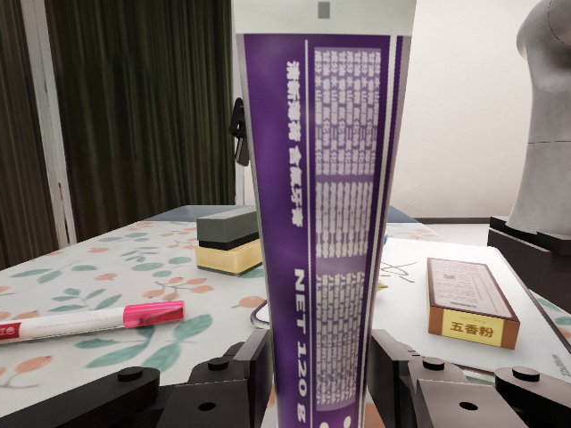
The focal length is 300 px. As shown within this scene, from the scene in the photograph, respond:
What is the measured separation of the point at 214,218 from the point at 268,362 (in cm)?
25.5

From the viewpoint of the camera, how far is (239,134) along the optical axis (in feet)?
1.45

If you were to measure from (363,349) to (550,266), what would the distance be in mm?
476

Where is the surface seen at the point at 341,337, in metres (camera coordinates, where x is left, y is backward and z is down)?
(-0.017, -0.090, 0.038)

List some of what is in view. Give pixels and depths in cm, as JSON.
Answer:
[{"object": "yellow sponge", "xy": [228, 265], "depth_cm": 34.5}, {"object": "grey eraser", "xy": [223, 236], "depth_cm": 33.7}]

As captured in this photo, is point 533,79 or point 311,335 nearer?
point 311,335

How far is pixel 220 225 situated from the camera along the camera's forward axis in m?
0.34

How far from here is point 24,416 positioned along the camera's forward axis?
54 mm

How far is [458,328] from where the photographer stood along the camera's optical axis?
0.20 m

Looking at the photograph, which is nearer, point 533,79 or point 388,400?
point 388,400

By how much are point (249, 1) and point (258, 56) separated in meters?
0.02

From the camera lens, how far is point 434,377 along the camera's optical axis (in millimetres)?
64

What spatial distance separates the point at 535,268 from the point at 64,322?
0.57 m

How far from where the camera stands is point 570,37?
1.305ft

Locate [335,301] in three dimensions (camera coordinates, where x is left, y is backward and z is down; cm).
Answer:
(-1.5, -8.8, 2.6)

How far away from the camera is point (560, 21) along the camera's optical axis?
395 mm

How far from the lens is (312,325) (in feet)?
0.29

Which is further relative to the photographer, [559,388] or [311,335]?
[311,335]
